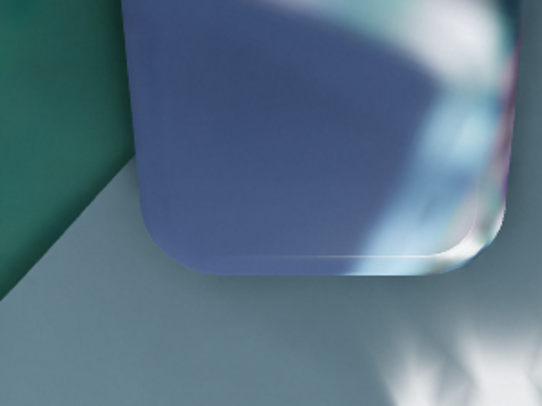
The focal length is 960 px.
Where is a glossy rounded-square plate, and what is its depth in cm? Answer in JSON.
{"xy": [314, 64], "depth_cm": 9.2}
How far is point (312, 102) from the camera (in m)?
0.094
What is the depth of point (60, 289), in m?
0.107
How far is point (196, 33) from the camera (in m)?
0.091
